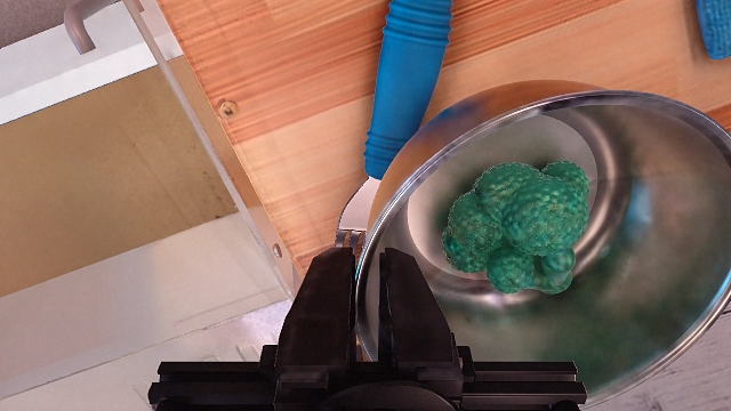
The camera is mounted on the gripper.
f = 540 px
**depth from camera for the green toy broccoli at (538, 217)
Reply in plain English.**
It's about 165 mm away.

**Tell me if the point at (586, 361) is beyond 300 mm from the camera. (Y/N)**
N

**How distant is the green toy broccoli at (538, 217) from the point at (520, 270)? Reply in plain English.**
Approximately 20 mm.

**Measure the point at (586, 361) to the point at (508, 317), straight line. Reply in plain English.**
approx 33 mm

